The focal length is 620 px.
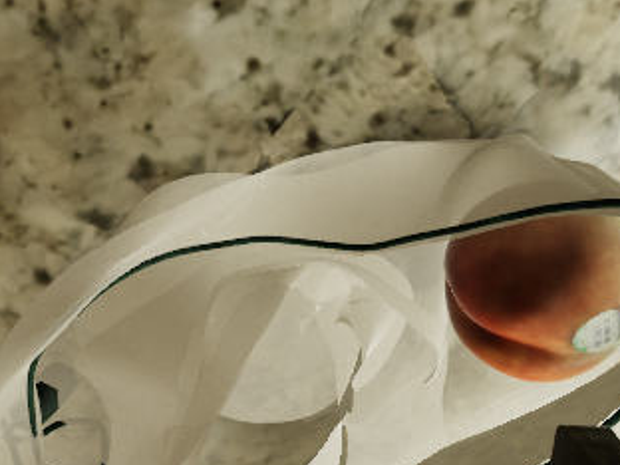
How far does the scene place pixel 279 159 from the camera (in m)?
0.217

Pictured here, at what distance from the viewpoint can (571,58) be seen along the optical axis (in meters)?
0.229

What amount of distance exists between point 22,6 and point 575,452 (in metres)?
0.174

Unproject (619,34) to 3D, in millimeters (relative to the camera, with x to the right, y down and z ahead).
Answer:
(107, -69, 230)

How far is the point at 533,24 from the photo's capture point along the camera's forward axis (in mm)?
219

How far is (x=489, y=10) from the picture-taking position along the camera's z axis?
21.3cm

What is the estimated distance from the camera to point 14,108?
0.609ft

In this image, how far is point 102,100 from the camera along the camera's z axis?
19.2 centimetres

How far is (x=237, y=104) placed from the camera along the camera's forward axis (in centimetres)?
20.4

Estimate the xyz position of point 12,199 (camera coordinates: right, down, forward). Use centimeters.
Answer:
(-9.8, -1.1, 19.8)

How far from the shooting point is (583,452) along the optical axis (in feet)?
0.282

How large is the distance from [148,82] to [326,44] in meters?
0.058

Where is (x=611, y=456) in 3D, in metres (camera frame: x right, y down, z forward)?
(0.040, 0.030, 0.086)

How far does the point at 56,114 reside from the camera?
0.190 m

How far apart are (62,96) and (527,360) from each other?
0.174m

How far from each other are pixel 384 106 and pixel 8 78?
12.0 cm
